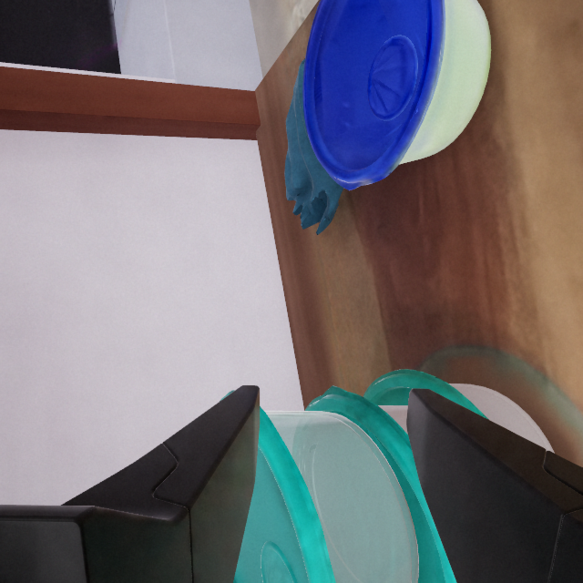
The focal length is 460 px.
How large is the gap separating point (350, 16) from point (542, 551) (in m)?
0.317

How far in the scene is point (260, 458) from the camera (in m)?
0.211

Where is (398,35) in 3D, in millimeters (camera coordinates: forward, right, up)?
(257, 60, 144)

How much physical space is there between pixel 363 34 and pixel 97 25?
0.787 metres

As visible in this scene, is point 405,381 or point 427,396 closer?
point 427,396

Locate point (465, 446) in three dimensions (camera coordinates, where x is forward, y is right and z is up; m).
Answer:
(0.076, 0.029, -0.026)

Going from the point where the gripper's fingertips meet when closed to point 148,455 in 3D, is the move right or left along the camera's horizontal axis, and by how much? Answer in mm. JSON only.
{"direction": "left", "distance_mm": 31}

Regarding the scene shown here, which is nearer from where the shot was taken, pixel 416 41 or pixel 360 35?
pixel 416 41

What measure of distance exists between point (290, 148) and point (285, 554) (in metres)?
0.346

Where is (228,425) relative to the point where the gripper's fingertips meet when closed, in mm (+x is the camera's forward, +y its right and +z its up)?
(-28, -21, 4)

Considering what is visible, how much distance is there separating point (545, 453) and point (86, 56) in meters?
0.994

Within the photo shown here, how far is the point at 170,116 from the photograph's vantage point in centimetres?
50.0

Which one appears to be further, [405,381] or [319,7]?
[319,7]

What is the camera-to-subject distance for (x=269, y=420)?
7.75 inches

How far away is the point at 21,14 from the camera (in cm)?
80.4

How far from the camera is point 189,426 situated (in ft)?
0.256

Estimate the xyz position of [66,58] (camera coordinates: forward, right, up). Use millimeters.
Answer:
(828, -408, 422)

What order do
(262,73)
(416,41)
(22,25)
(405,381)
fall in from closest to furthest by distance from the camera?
1. (416,41)
2. (405,381)
3. (262,73)
4. (22,25)

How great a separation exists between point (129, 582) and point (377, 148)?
0.907 feet

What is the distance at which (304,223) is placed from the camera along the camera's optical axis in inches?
16.32

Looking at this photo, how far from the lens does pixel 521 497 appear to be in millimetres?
61

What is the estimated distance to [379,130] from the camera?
10.99 inches

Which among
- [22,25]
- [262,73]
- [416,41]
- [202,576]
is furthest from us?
[22,25]

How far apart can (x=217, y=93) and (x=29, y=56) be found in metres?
0.495

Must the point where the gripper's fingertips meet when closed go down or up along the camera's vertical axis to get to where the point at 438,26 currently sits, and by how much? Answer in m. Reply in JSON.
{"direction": "up", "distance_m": 0.159}

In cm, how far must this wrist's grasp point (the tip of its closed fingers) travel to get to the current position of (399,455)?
11.3

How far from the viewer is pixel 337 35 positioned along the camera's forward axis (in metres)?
0.309
